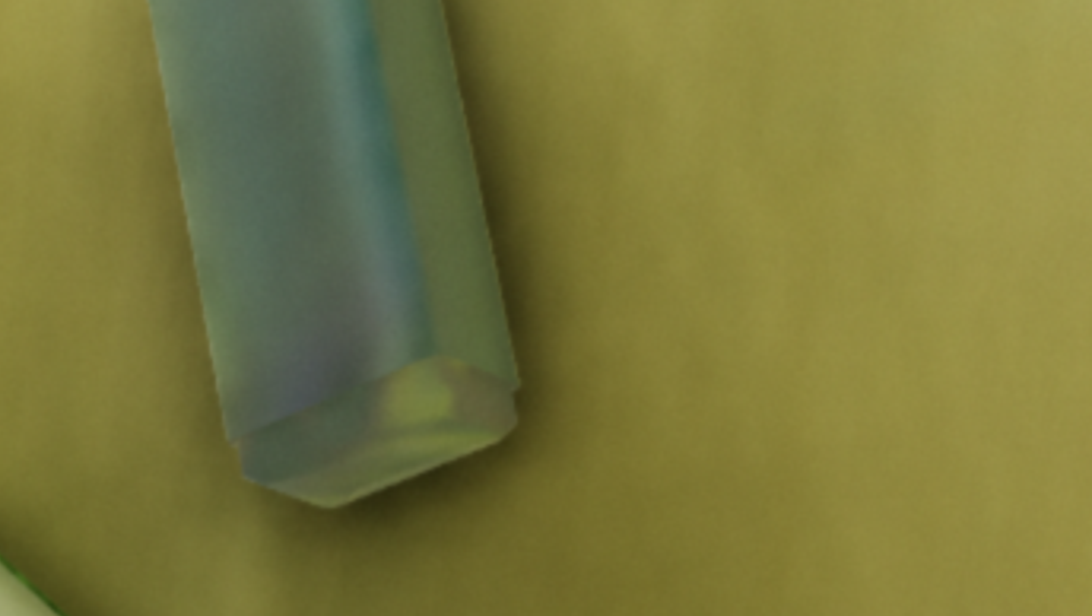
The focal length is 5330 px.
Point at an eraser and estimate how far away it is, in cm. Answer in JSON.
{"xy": [319, 303], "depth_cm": 32.0}
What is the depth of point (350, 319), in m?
0.319
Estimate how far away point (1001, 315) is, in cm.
30.3
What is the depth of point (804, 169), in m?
0.313
